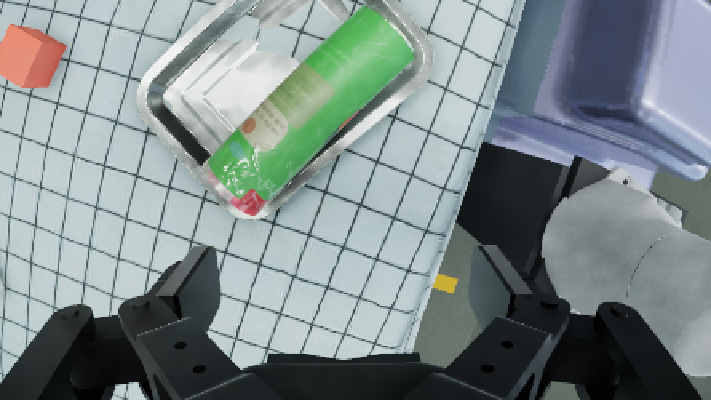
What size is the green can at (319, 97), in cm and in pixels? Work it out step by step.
Physical size: about 19.3 cm
Endpoints: (227, 188), (394, 24)
Apparent size = sqrt((394 - 227)^2 + (188 - 24)^2) = 234 px
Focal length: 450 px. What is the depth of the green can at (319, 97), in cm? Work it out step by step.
Distance from the camera = focal length * physical size / apparent size = 450 * 19.3 / 234 = 37.1 cm
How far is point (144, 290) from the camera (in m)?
0.460
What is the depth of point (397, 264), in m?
0.476
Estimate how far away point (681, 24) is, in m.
0.387
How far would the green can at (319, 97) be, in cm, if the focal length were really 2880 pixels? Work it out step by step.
Distance from the camera = focal length * physical size / apparent size = 2880 * 19.3 / 234 = 237.5 cm
